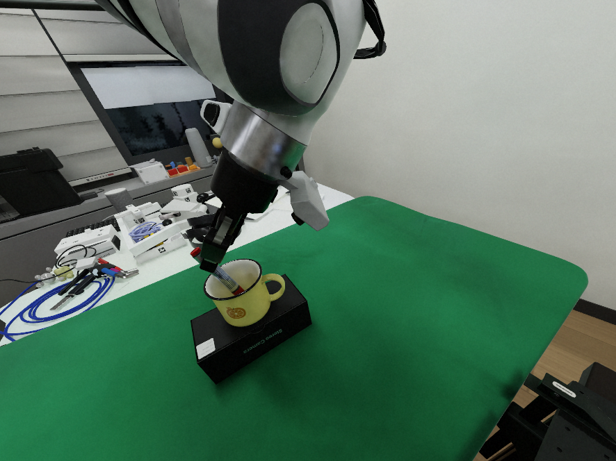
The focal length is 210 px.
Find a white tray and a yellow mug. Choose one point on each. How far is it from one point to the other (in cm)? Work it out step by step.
White tray: pixel (172, 242), depth ≈ 79.0 cm
Yellow mug: pixel (243, 309), depth ≈ 34.1 cm
Gap in the image plane ≈ 44.3 cm
Depth gap = 79.0 - 34.1 = 44.9 cm
Distance = √(gap in the image plane² + depth gap²) = √(44.3² + 44.9²) = 63.1 cm
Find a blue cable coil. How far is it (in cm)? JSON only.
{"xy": [37, 303], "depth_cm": 62.2}
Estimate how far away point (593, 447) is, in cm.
23.5
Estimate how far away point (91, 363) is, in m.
0.434
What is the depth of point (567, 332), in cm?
106.0
